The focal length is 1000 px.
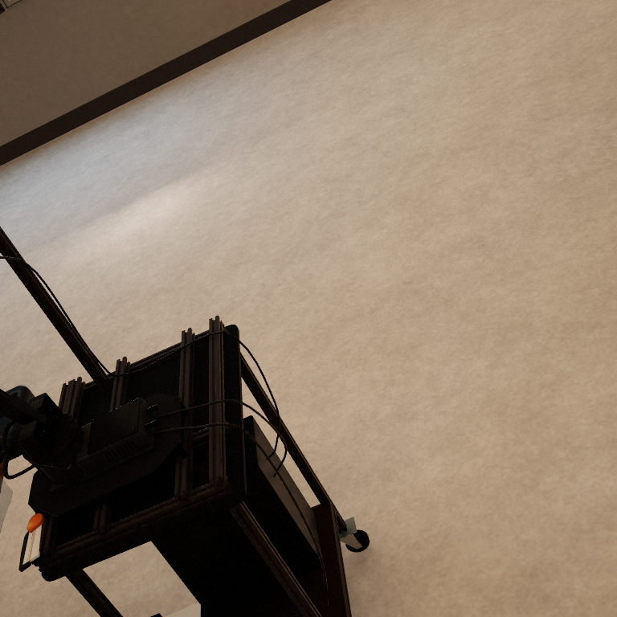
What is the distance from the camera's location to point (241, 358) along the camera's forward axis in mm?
1922

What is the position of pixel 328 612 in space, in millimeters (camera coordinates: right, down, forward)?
(39, 577, 1892)

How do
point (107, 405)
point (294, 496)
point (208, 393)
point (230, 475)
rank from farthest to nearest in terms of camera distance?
1. point (294, 496)
2. point (107, 405)
3. point (208, 393)
4. point (230, 475)

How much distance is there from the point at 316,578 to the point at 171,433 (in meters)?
0.56

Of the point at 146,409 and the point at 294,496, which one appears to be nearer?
the point at 146,409

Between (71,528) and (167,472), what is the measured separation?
7.11 inches

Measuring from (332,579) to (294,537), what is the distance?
0.373 ft

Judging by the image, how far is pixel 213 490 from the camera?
1.51 metres

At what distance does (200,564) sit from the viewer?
6.387 ft

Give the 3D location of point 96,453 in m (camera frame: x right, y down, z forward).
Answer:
(-0.333, 0.228, 1.567)

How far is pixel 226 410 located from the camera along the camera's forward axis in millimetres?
1701

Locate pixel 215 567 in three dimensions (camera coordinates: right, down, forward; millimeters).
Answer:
(-182, 508, 1956)

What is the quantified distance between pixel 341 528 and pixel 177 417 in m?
0.71

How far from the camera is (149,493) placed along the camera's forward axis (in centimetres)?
160.9

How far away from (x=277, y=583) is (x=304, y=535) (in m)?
0.13

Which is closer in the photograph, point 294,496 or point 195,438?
point 195,438

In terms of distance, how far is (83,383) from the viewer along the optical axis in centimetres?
193.6

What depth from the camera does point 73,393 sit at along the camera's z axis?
1906mm

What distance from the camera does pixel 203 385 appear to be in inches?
70.68

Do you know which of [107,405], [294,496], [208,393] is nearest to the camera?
[208,393]

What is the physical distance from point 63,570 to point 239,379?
0.44 m

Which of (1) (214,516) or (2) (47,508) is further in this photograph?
(1) (214,516)

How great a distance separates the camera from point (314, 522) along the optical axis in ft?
6.84
